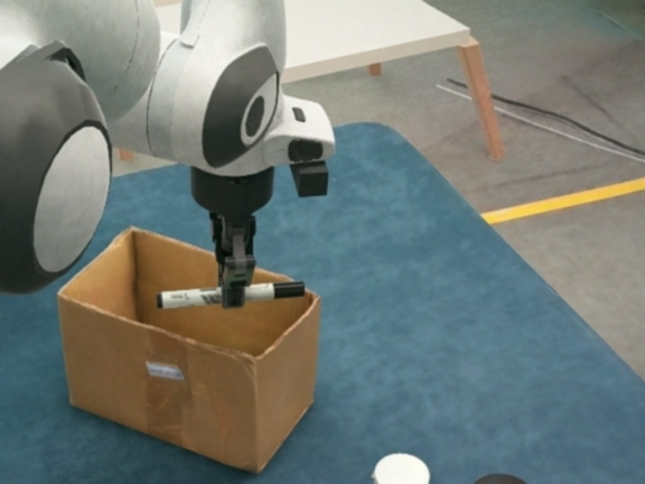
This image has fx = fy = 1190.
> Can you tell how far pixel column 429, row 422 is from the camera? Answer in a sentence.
The camera is 1.29 m from pixel column 429, row 422.
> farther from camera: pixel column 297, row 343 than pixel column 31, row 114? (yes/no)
Yes.
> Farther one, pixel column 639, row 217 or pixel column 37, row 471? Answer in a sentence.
Pixel column 639, row 217 is more distant.
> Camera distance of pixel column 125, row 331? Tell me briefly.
Estimated at 1.18 m.
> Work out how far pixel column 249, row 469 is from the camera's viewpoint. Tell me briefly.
Roughly 1.22 m from the viewpoint.
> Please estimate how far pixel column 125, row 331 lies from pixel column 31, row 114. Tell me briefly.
About 0.71 m.
